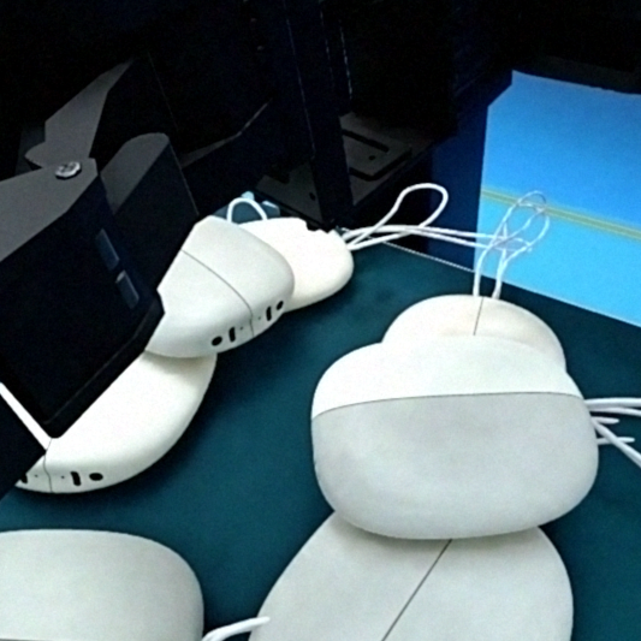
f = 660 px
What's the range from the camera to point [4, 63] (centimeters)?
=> 11.3 cm
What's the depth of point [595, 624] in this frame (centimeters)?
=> 23.2 cm
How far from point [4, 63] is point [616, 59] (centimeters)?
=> 17.9 cm
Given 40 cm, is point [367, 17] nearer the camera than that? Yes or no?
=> yes
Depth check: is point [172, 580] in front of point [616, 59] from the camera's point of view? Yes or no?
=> no
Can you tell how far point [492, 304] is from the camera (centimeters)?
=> 33.1 cm
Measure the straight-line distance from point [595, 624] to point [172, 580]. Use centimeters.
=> 14.0 cm
